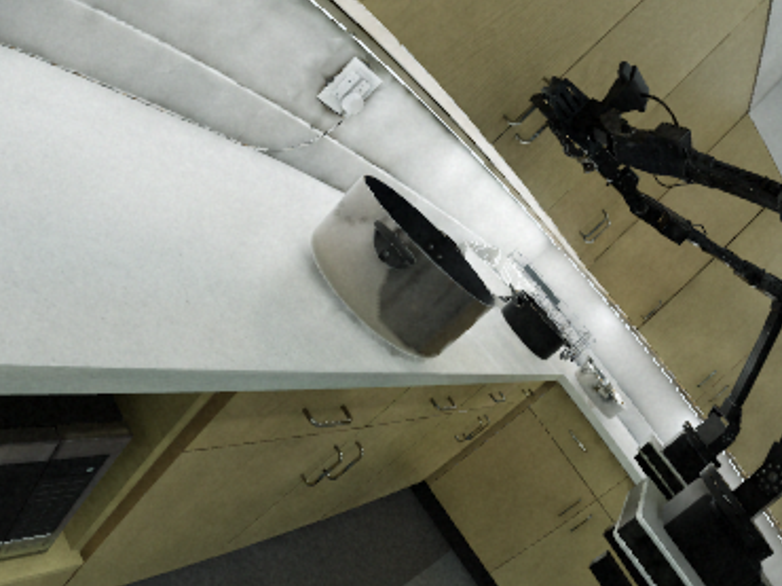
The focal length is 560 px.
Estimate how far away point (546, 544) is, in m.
2.028
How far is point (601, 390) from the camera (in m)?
2.042
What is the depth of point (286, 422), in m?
0.781
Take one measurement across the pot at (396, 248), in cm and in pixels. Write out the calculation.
True span ~ 28.2 cm
Opposite edges: (333, 207), (462, 336)
Span in pixels = sqrt((462 - 333)**2 + (336 - 207)**2) = 182 px
